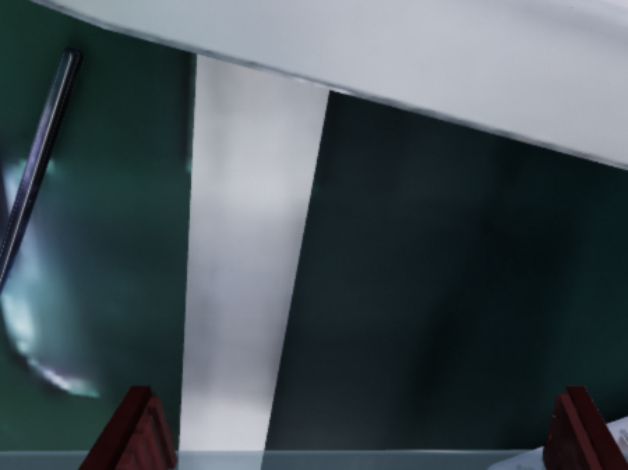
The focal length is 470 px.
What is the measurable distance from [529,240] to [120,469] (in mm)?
136

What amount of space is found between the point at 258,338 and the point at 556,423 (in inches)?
5.01

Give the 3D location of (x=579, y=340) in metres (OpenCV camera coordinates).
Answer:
(0.109, 0.043, 0.186)

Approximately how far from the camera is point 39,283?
19.7 centimetres

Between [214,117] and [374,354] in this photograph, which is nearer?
[214,117]

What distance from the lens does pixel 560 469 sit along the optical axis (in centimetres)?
9.6

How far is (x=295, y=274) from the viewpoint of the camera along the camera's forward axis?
0.596ft

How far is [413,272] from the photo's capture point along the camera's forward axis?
17.5 centimetres

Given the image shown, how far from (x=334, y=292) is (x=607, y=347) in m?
0.115

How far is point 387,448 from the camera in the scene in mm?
236

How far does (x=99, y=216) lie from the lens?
0.176 meters

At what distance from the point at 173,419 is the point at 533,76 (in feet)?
0.751

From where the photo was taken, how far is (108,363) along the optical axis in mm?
219

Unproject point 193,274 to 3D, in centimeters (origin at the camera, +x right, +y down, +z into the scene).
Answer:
(-4.4, 1.4, 18.7)

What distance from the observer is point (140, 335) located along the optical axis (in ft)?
0.682

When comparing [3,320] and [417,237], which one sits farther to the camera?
[3,320]

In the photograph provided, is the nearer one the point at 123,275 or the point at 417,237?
the point at 417,237
